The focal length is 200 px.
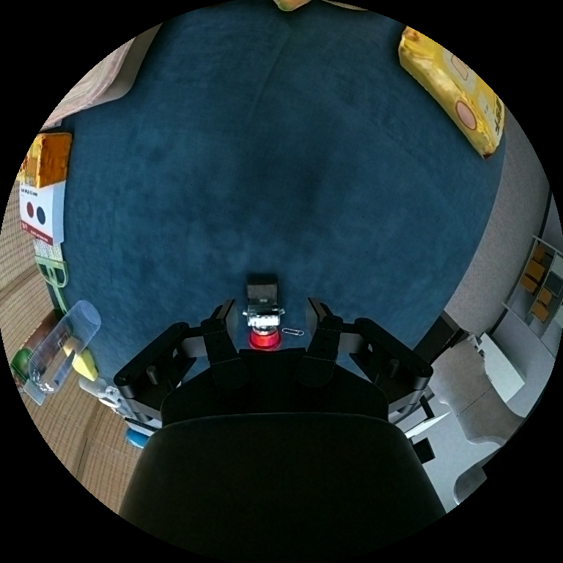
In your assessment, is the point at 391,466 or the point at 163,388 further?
the point at 163,388

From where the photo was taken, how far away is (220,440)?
21 mm

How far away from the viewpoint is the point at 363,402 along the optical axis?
2.11 inches

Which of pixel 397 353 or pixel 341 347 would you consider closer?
pixel 397 353

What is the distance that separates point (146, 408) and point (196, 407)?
2.8 centimetres

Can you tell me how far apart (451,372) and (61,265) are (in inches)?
28.48

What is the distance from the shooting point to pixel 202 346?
0.10m

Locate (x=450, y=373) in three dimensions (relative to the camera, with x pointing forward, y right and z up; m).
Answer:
(0.276, 0.361, -0.196)

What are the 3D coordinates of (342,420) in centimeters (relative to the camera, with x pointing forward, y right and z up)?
(2.6, 1.0, -2.3)

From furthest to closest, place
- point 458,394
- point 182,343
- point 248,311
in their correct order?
point 458,394 > point 248,311 > point 182,343

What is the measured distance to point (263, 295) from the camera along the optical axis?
0.632ft

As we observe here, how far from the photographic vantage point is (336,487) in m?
0.01

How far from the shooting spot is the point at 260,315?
18.2 cm

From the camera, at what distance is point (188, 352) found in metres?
0.10

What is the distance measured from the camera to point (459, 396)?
0.23m

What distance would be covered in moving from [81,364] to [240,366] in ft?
1.52

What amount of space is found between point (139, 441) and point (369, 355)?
98.3 centimetres
